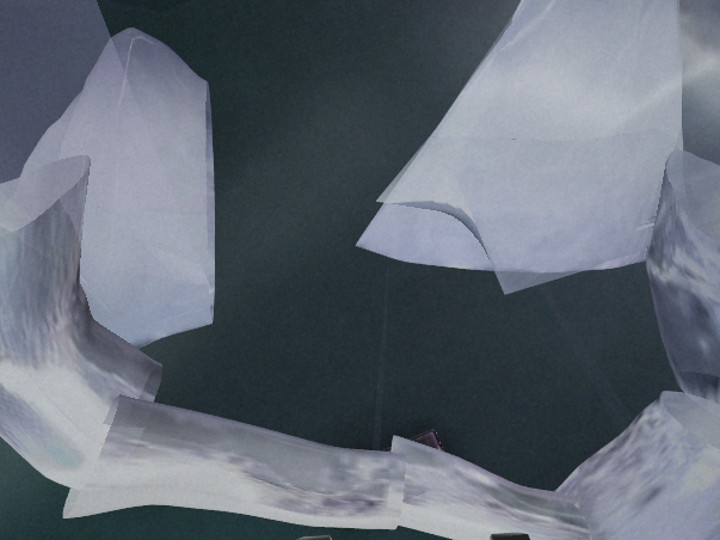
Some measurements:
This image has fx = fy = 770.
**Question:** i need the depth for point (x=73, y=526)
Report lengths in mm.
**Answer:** ~238 millimeters

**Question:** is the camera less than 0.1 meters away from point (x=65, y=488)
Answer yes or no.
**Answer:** no

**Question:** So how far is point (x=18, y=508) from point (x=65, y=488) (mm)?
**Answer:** ~16 millimeters

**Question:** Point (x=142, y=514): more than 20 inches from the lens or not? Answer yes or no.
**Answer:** no

